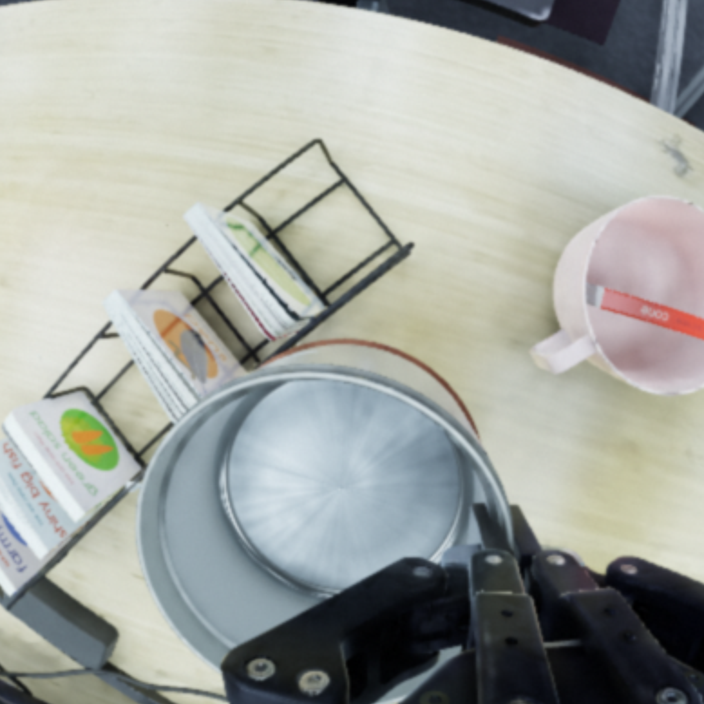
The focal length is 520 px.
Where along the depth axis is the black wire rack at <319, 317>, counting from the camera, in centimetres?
About 27.1 centimetres.
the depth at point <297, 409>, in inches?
About 7.8 inches.
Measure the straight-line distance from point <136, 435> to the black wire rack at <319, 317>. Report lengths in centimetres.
About 22.3 centimetres.
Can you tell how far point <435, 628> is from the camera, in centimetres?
About 10.8 centimetres.
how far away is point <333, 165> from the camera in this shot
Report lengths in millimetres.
About 368 millimetres.
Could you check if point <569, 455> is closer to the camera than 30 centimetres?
No.
